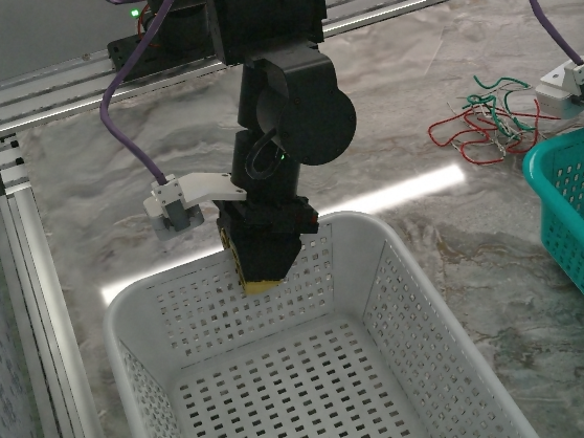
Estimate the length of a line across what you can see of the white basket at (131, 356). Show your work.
True size: about 28.5 cm
Edges: (102, 331), (465, 331)
Apparent size = 465 - 102 = 363 px
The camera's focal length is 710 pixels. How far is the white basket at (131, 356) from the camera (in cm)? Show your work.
Distance from the camera = focal length * true size / apparent size = 710 * 28.5 / 363 = 55.7 cm
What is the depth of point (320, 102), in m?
0.479
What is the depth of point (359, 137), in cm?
84.4
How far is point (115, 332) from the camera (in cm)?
57.7
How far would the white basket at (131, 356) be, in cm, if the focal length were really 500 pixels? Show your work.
Distance from the camera = focal length * true size / apparent size = 500 * 28.5 / 363 = 39.3 cm
